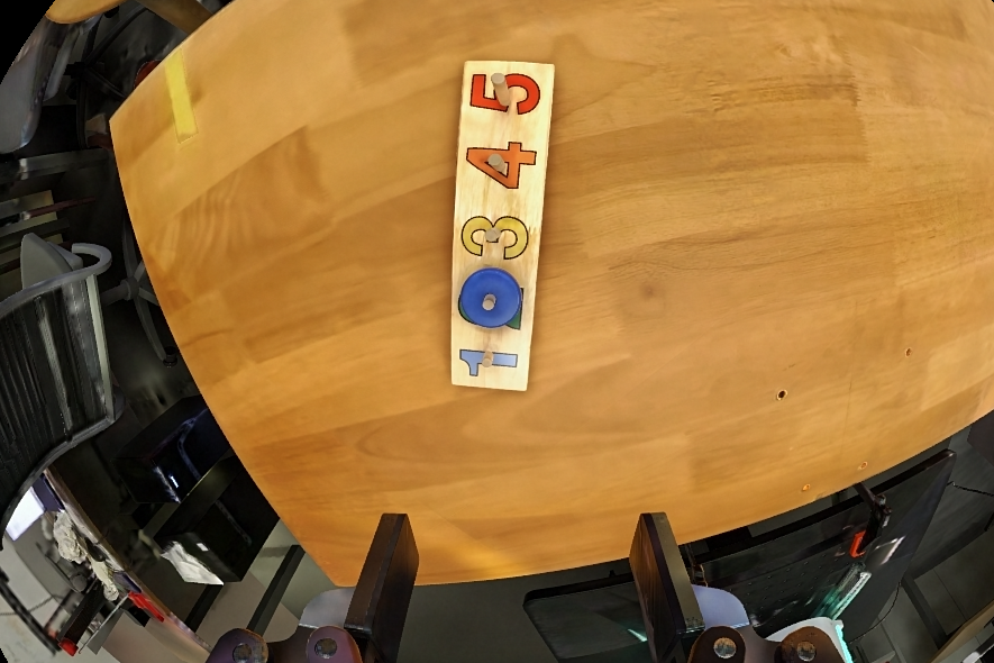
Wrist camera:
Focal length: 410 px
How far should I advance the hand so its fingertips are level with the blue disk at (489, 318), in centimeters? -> 16.1 centimeters
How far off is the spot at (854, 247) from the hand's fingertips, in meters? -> 0.317 meters
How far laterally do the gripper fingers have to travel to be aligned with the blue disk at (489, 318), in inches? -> left 0.9 inches
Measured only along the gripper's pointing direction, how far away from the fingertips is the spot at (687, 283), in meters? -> 0.178 meters
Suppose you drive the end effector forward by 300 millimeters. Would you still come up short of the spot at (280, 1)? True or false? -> false
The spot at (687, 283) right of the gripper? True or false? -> true
